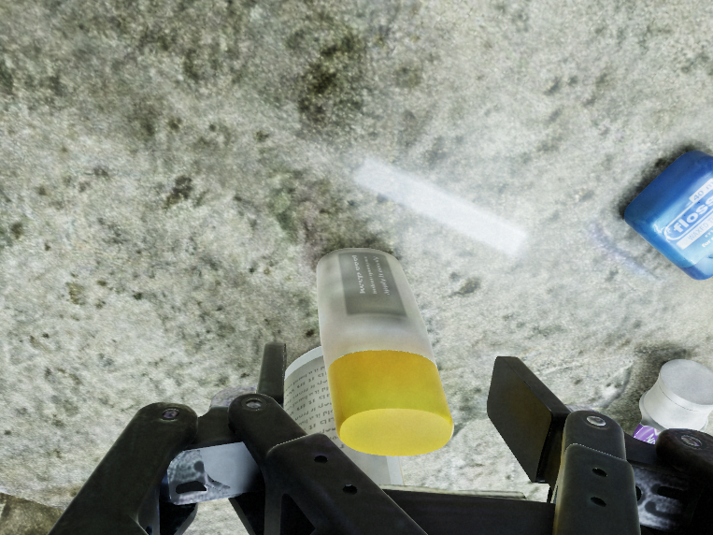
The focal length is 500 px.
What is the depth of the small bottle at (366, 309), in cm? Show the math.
Physical span ≈ 4.0 cm
Edges: (317, 312), (417, 306)
Span in pixels = √((417 − 317)² + (312 − 306)²) = 100 px
Depth = focal length × physical span ÷ span in pixels = 500 × 4.0 ÷ 100 = 20.0 cm
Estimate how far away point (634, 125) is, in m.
0.215
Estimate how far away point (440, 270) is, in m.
0.252
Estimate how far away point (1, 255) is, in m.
0.251
